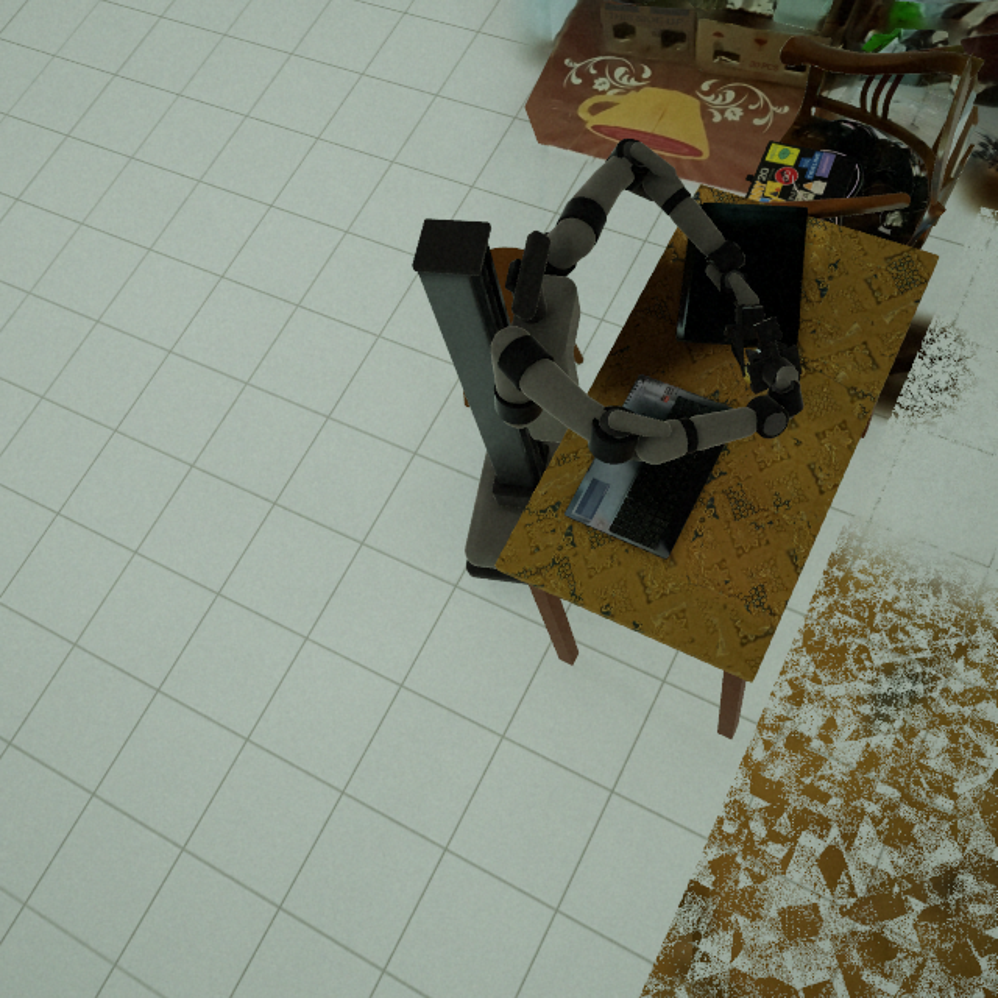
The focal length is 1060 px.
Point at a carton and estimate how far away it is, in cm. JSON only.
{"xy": [619, 30], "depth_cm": 361.3}
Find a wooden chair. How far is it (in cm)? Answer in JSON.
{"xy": [920, 61], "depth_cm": 259.2}
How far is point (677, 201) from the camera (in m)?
2.205
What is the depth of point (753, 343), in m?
2.191
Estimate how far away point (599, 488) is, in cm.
220.3
